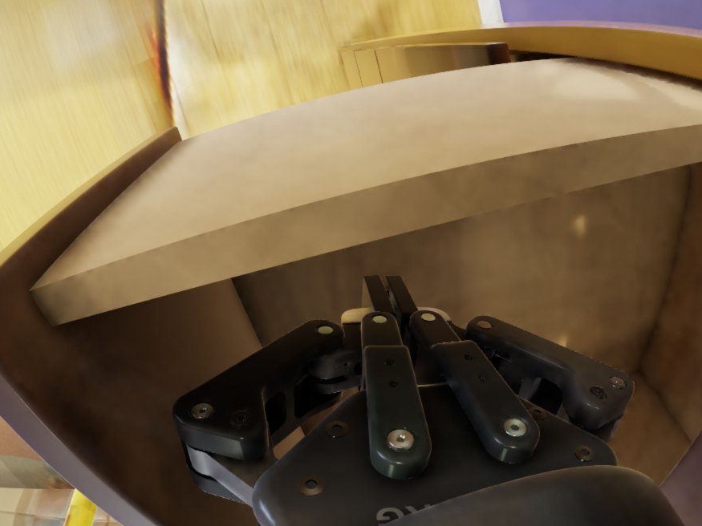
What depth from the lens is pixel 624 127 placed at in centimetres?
7.1

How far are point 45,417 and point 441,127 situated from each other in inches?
4.35

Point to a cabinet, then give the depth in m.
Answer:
(610, 36), 0.129 m

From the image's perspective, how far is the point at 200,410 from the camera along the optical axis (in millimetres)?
82

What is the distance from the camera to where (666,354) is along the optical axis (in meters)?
0.307

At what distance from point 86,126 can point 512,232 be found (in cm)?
105.9

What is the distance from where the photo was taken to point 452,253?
0.792 ft

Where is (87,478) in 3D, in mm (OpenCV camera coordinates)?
(-61, 52, 70)

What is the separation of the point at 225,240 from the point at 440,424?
6.2cm

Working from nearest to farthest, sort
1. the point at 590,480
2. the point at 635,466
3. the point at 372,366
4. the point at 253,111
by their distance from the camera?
the point at 590,480
the point at 372,366
the point at 635,466
the point at 253,111

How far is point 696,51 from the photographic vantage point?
0.088m

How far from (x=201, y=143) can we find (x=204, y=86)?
85.8 cm

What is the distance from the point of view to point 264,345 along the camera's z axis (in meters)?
0.257

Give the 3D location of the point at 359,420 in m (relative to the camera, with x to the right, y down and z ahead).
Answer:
(0.002, 0.036, 0.085)

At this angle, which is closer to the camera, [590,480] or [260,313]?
[590,480]

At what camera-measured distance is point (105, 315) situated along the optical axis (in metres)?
0.093

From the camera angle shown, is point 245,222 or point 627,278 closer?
point 245,222

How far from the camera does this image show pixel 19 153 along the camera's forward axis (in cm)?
82.8
